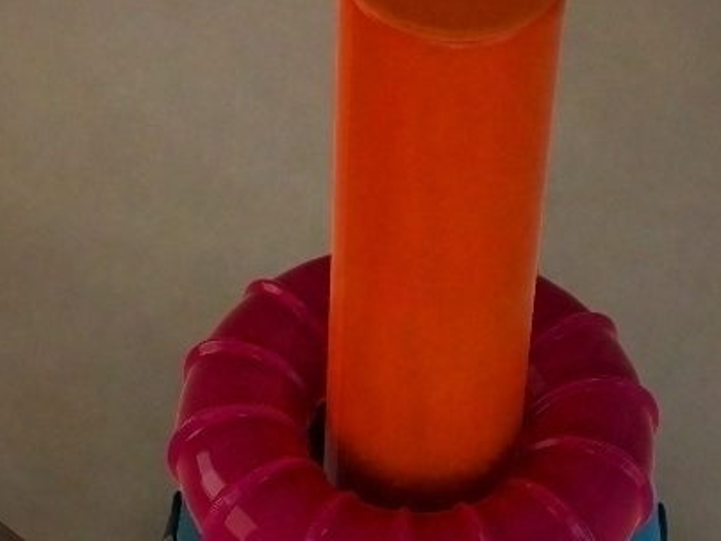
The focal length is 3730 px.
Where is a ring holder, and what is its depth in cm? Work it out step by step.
Position in the image: (427, 245)
Edge pixels: (334, 189), (542, 210)
Apparent span = √((542 - 334)² + (210 - 189)²) = 209 px
Real span ≈ 3.7 cm
Depth = focal length × real span / apparent span = 3730 × 3.7 / 209 = 66.0 cm
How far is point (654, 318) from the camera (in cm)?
83.8
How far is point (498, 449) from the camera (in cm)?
70.9
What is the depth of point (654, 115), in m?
0.883
